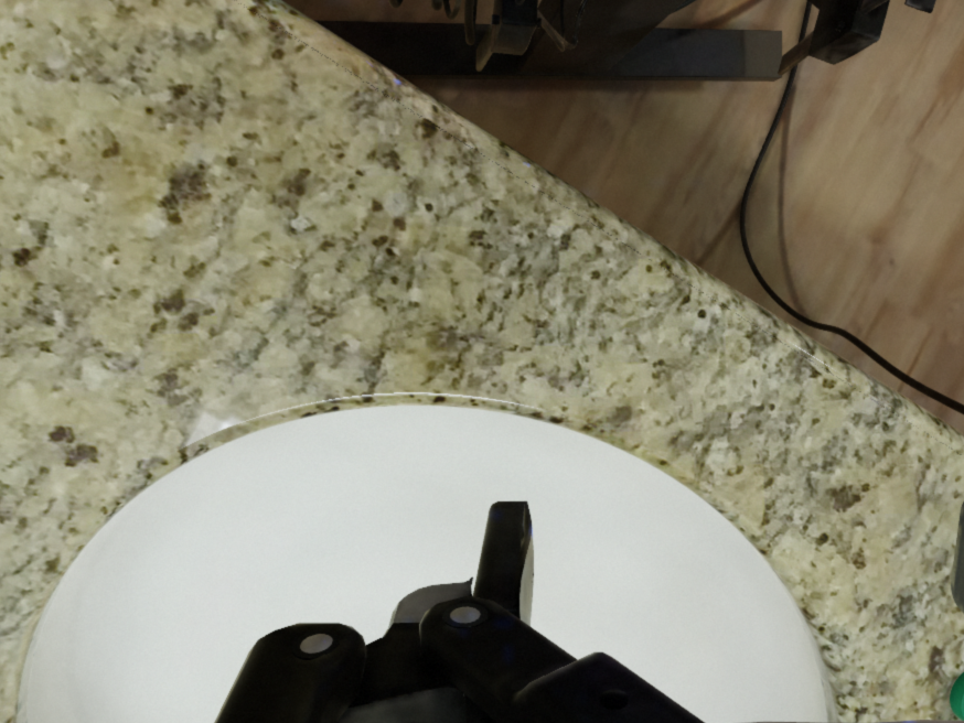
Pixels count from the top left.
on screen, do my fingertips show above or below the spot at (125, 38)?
Below.
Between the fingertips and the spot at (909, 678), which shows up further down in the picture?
The spot at (909, 678).
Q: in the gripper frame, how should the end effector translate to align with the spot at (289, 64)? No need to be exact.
Left by 15 cm; up by 11 cm.
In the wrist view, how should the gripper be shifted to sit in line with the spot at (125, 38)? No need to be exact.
Left by 21 cm; up by 12 cm.
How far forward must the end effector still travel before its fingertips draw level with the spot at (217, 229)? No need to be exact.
20 cm.
